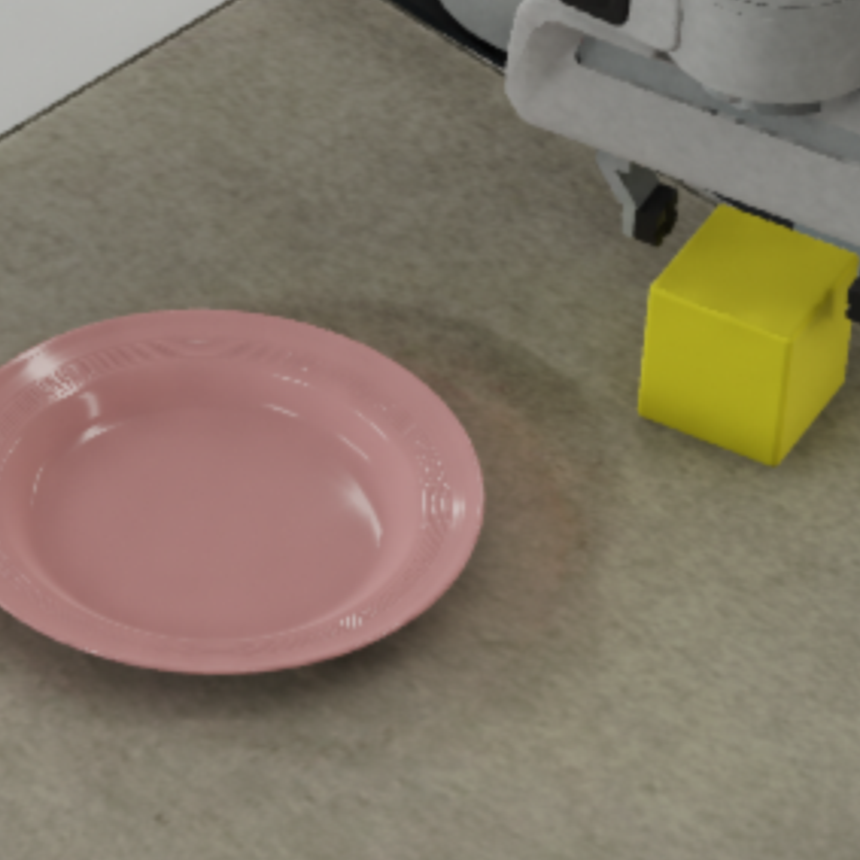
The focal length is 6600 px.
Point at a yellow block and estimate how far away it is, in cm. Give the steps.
Pixel: (749, 341)
Edge pixels: (707, 440), (787, 228)
Apparent size = √((787 - 707)² + (440 - 228)²) = 227 px
Real size ≈ 8.4 cm
Distance from the camera = focal length · real size / apparent size = 6600 · 8.4 / 227 = 244.2 cm
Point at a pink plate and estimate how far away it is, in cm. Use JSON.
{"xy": [129, 484], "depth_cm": 241.8}
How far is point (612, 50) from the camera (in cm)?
238.9
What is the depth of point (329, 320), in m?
2.50
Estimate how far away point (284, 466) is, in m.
2.43
